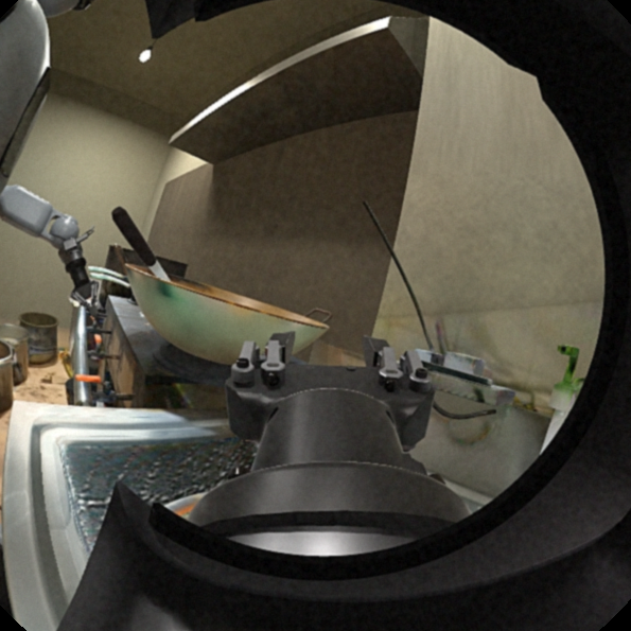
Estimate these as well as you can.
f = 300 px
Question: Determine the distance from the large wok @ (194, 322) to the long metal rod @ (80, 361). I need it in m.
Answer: about 0.369m

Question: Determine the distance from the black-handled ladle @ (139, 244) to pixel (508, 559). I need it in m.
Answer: about 0.459m

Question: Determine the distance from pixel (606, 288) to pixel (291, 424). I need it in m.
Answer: about 0.079m

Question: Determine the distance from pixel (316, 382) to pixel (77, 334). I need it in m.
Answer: about 0.904m

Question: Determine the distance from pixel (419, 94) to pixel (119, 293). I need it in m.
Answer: about 1.569m

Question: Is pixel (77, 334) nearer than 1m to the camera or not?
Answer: yes

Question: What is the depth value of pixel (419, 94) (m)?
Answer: about 0.808m

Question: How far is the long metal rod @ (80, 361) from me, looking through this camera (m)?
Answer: about 0.532m

